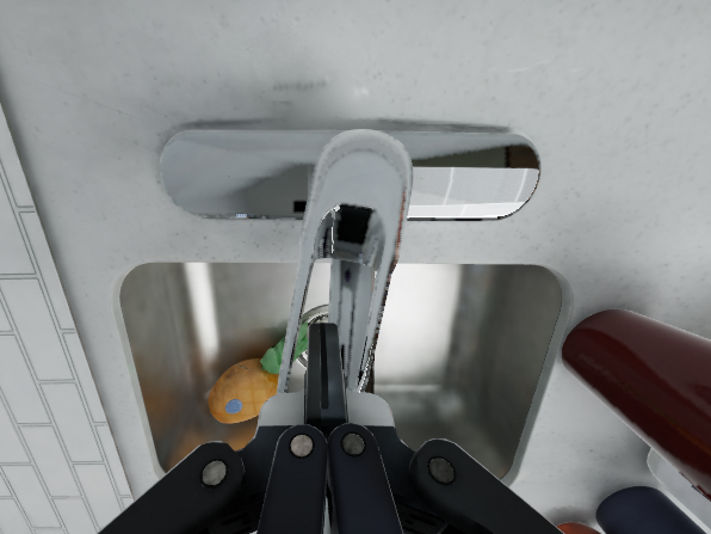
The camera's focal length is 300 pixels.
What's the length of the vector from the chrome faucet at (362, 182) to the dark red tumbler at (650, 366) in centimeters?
Around 22.8 centimetres
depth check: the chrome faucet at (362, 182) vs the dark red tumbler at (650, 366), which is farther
The dark red tumbler
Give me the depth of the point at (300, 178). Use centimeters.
Around 19.7 centimetres
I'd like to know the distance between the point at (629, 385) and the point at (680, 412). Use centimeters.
Around 3.0 centimetres
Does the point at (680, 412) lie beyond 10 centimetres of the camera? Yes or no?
Yes
